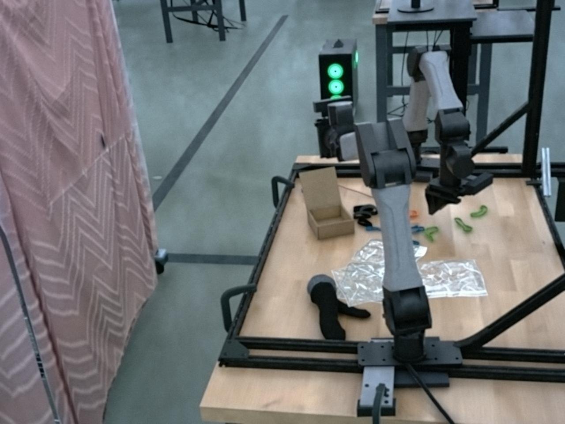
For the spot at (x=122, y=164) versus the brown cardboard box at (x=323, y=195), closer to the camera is the brown cardboard box at (x=323, y=195).
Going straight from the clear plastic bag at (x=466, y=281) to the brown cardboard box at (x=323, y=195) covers 1.6ft.
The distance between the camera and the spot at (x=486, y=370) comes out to 4.2ft.
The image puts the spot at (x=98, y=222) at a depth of 7.9ft.
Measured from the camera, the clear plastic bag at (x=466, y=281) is 5.1ft away.
